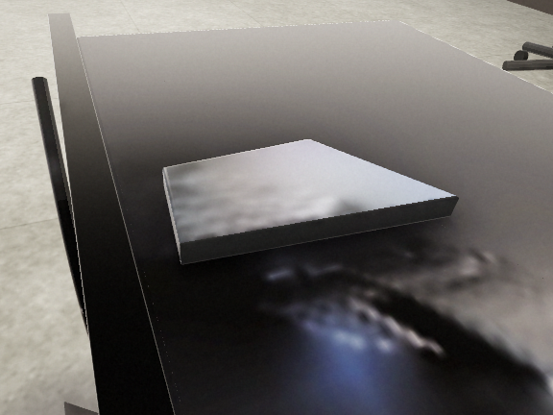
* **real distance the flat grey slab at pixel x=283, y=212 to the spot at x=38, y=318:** 72.9 centimeters
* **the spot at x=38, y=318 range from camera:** 68.3 centimeters
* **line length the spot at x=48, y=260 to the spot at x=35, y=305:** 10.4 centimeters
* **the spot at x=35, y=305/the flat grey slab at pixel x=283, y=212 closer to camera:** The flat grey slab at pixel x=283, y=212
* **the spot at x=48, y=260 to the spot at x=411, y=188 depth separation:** 66.6 centimeters
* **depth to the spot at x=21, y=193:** 92.3 centimeters
